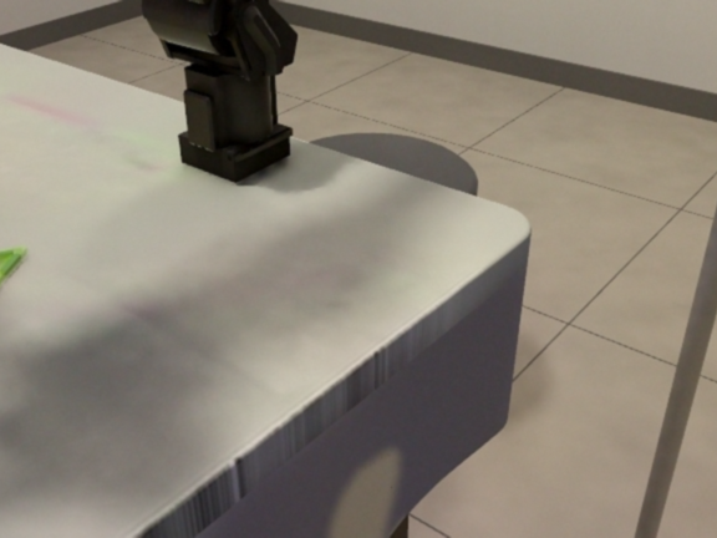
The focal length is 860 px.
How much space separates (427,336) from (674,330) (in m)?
1.352

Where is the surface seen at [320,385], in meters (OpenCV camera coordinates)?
(-0.020, 0.060, 0.443)

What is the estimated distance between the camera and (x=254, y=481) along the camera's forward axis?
0.415m

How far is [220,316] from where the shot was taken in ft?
1.622

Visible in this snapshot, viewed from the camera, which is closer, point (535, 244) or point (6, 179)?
point (6, 179)

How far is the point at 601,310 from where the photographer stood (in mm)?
1783

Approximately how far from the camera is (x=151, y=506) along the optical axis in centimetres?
37.4

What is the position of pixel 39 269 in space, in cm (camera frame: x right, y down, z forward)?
(-20.1, 0.0, 53.7)

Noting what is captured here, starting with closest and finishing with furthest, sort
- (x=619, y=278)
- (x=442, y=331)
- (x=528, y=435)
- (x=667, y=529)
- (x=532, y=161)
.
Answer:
(x=442, y=331), (x=667, y=529), (x=528, y=435), (x=619, y=278), (x=532, y=161)

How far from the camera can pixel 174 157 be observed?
0.676 m

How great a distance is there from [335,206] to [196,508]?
0.901 feet

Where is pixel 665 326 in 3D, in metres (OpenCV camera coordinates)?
(0.606, 0.115, 1.736)

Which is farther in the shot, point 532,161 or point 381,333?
point 532,161

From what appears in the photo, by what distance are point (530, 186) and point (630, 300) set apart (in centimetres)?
53.5

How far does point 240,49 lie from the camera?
0.575 metres

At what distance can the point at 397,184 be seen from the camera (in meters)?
0.634

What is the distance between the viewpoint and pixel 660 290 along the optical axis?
184.4 cm

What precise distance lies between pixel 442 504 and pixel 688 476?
401 mm

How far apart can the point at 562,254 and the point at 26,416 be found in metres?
1.669

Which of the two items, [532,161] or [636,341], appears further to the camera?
[532,161]

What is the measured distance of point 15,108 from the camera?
76.5cm

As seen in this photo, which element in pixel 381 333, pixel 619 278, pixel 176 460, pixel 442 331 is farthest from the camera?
pixel 619 278

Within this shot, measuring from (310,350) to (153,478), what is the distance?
11.6 centimetres
